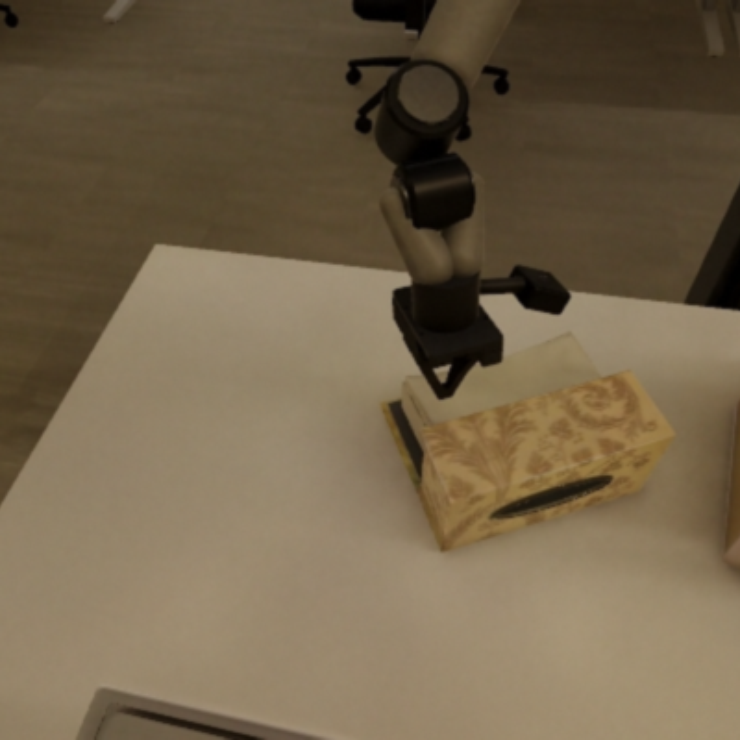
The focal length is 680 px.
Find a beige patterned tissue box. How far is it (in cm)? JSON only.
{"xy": [472, 493], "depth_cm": 62.0}
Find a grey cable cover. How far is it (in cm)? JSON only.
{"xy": [119, 696], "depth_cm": 63.2}
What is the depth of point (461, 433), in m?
0.659
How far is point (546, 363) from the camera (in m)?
0.761
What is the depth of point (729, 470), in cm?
75.0
